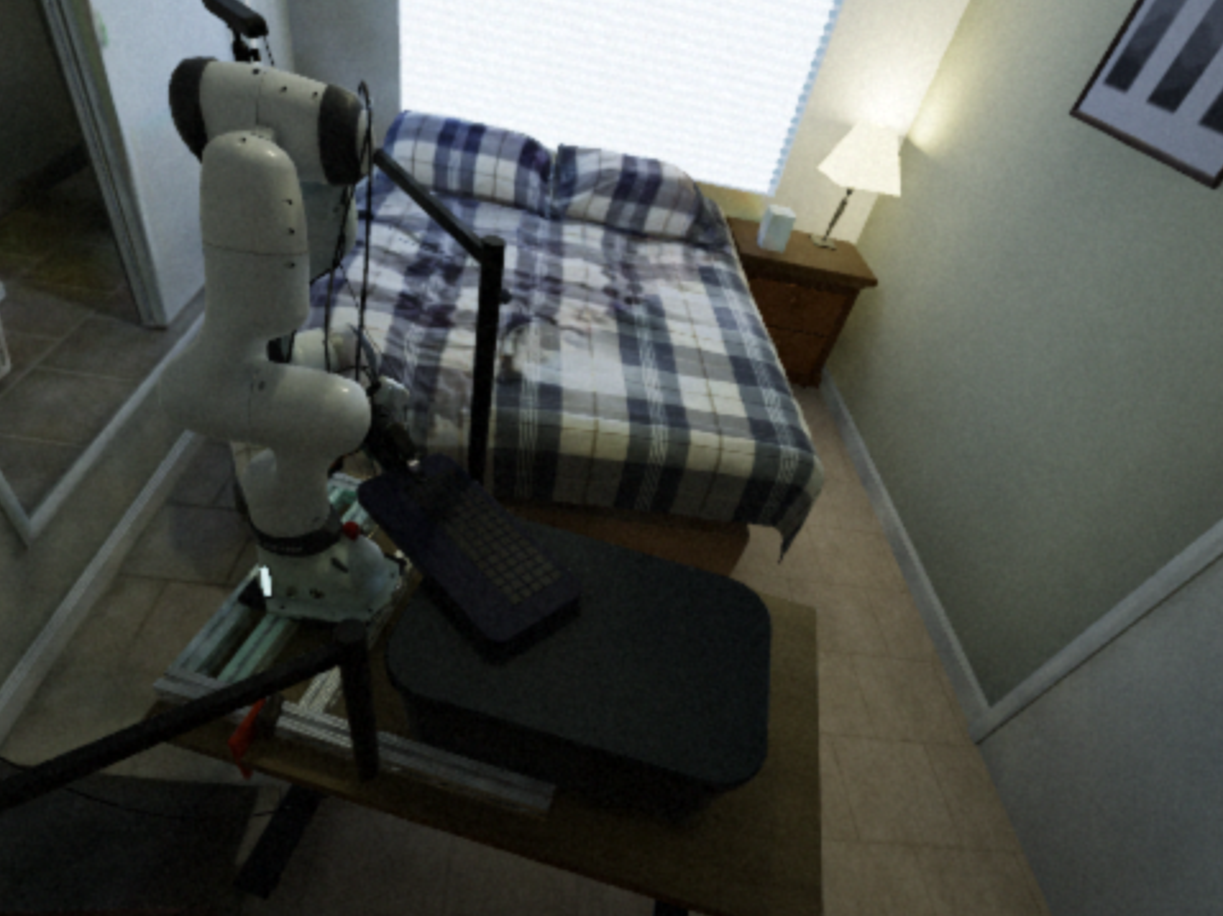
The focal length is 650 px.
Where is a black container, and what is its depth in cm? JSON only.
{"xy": [615, 697], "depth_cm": 85.8}
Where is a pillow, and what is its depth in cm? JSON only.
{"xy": [612, 200], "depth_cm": 252.4}
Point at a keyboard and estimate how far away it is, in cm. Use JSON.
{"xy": [438, 520], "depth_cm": 98.8}
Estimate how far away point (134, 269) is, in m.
2.01
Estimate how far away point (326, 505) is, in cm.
97.4
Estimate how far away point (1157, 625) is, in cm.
153.4
